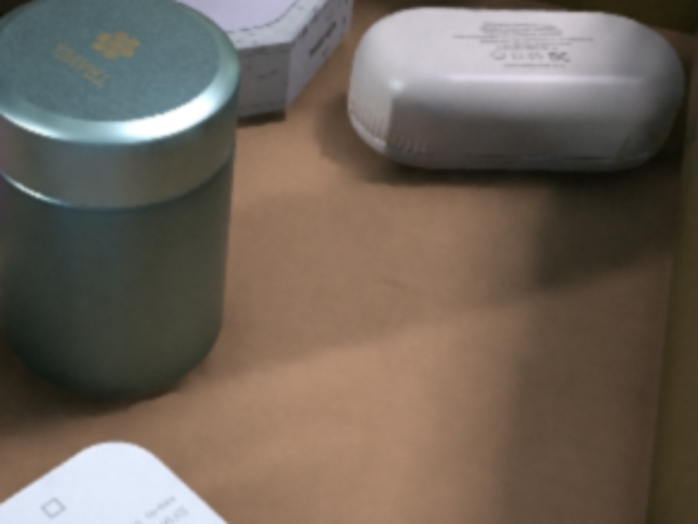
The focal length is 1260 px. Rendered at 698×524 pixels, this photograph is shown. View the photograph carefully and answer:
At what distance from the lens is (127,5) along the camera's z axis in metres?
0.21

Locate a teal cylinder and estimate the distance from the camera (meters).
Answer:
[127,284], 0.211 meters

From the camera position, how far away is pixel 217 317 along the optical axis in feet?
0.78

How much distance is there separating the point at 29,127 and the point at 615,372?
5.01 inches

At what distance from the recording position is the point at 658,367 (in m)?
0.26

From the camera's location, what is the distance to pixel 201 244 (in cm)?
21.5

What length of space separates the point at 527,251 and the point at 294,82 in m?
0.07

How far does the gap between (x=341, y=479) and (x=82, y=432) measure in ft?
0.16

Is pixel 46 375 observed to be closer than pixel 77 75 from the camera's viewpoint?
No

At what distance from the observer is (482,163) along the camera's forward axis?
0.29m

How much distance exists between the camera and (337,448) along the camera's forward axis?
231 mm

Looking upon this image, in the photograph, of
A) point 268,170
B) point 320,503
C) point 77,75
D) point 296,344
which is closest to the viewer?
point 77,75

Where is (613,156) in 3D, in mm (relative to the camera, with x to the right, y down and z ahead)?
(60, -24, 292)

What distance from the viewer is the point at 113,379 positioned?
22.7cm

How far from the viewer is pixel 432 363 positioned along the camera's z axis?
0.819 ft

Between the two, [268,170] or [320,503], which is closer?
[320,503]

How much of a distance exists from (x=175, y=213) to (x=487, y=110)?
9.8cm

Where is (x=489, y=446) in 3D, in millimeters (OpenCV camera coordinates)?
(26, 34, 236)
